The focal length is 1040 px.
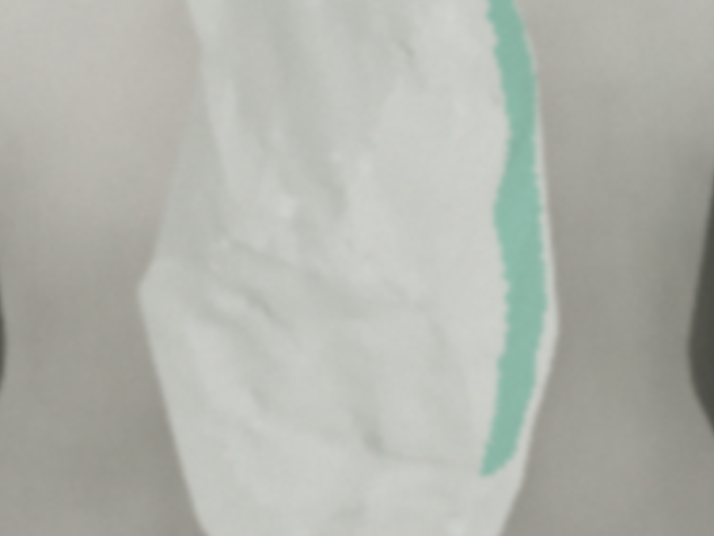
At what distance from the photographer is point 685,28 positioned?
0.290 feet

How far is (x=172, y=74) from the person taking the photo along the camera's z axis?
3.52 inches

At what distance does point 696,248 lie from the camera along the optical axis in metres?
0.099

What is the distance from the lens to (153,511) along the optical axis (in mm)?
114

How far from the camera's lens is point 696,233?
98 millimetres

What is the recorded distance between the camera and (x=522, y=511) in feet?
0.378

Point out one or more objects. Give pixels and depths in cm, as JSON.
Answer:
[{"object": "crumpled plastic wrapper", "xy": [400, 119], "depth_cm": 6.6}]
